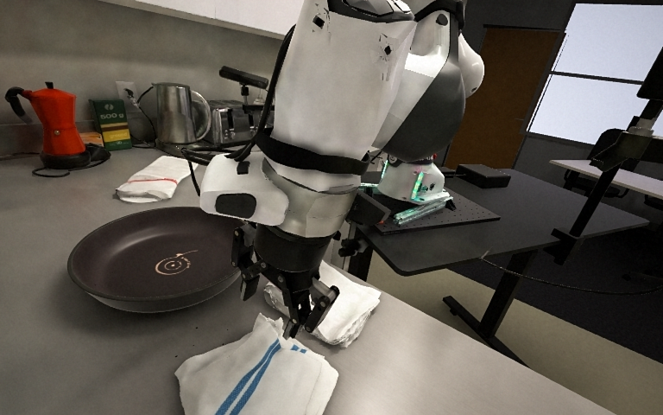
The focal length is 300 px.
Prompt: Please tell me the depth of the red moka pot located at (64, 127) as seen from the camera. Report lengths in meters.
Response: The camera is 0.899 m from the red moka pot located at (64, 127).

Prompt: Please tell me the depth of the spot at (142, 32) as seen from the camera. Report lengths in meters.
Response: The camera is 1.138 m from the spot at (142, 32).

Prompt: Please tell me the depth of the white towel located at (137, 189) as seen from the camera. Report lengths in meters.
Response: The camera is 0.846 m from the white towel located at (137, 189).

